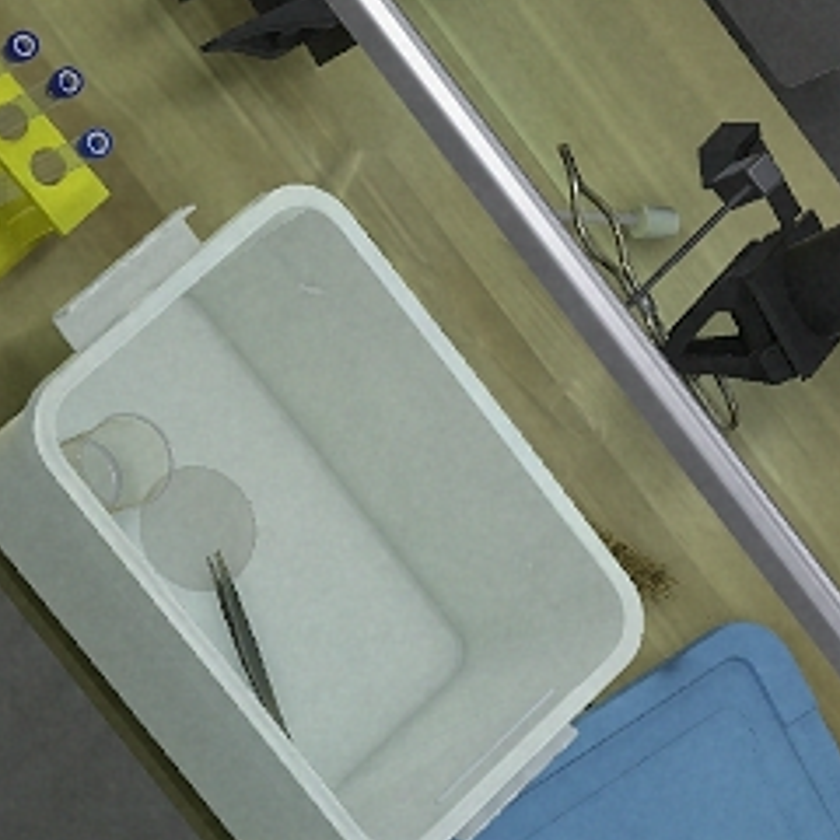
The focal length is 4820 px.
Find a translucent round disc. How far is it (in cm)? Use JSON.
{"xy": [180, 519], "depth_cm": 273.6}
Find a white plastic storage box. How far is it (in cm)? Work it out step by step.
Pixel: (369, 582)
Edges: (93, 280), (511, 797)
Apparent span = √((511 - 93)² + (797 - 280)²) = 665 px
True span ≈ 35.9 cm
Depth = focal length × true span / apparent span = 4820 × 35.9 / 665 = 260.2 cm
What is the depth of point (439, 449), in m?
2.706
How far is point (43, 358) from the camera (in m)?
2.711
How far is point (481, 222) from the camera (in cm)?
287.8
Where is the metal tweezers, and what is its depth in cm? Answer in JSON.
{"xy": [250, 649], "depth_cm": 273.6}
